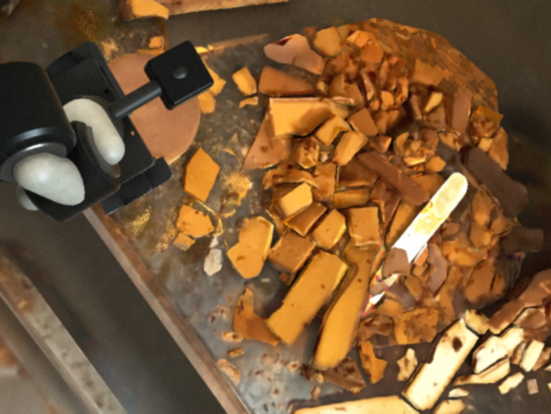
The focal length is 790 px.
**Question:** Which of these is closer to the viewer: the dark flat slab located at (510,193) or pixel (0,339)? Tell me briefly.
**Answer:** I'd say the dark flat slab located at (510,193).

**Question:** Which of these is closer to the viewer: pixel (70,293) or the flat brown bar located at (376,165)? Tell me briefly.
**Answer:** I'd say the flat brown bar located at (376,165).

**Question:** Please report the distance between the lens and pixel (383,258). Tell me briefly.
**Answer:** That's 1.06 m.

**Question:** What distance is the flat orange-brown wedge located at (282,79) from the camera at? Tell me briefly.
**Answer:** Roughly 1.07 m.

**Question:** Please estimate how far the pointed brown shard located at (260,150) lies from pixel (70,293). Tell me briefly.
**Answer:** About 0.83 m apart.

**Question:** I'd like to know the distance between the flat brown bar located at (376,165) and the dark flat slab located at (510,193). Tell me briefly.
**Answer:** I'd say 0.23 m.

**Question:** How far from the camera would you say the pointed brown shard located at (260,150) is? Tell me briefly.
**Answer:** Roughly 1.03 m.

